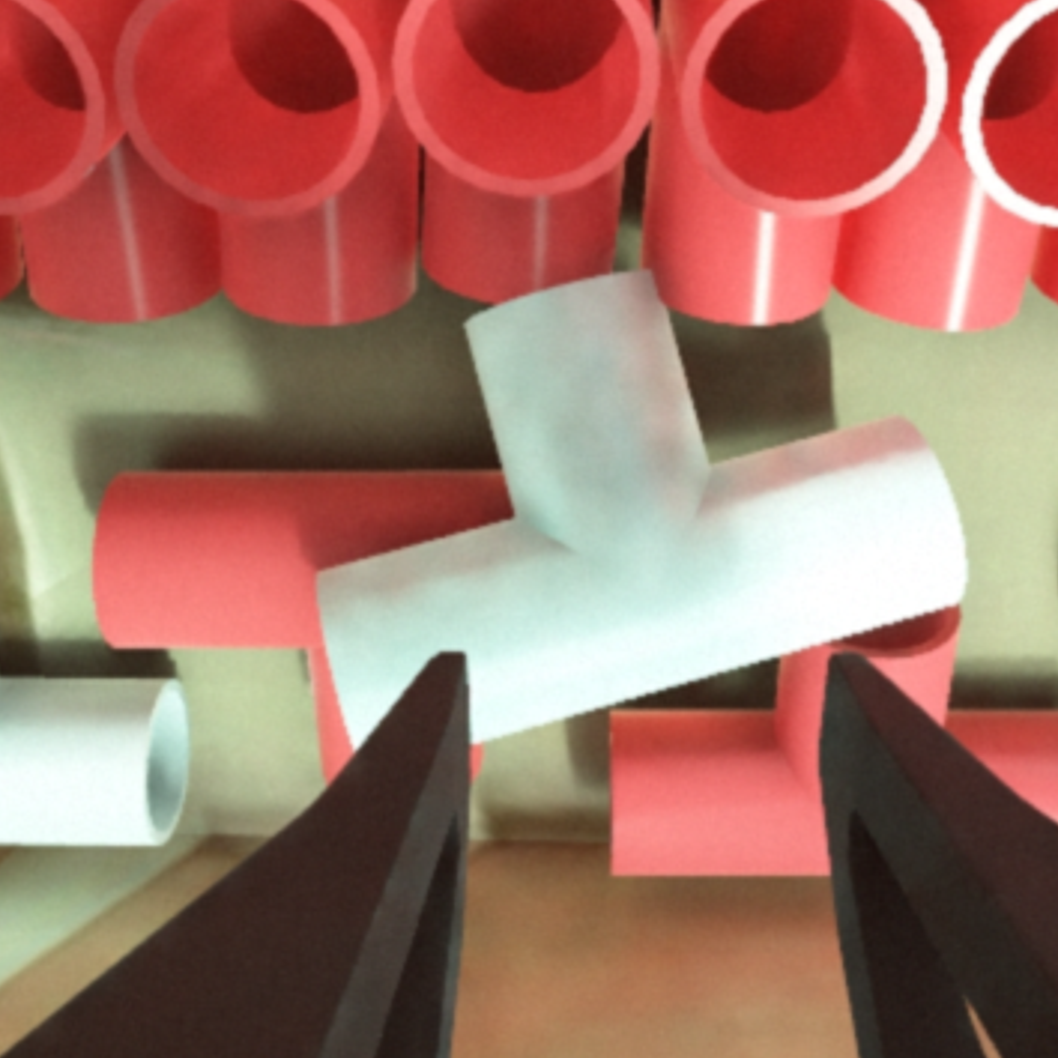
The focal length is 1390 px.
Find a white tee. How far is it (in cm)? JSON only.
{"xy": [736, 542], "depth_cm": 15.5}
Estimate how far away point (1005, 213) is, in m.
0.153
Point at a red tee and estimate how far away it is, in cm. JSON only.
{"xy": [527, 207], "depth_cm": 15.3}
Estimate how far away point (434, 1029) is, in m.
0.113
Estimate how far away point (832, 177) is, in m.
0.130
